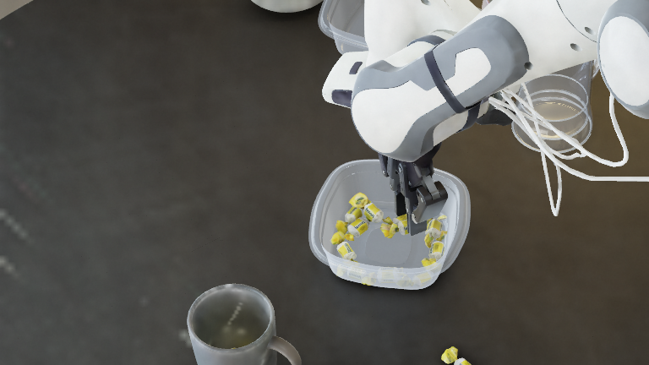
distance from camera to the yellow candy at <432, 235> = 1.9 metres.
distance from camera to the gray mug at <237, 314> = 1.7 metres.
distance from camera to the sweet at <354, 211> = 1.9 metres.
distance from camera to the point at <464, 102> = 1.5 metres.
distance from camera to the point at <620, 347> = 1.8 metres.
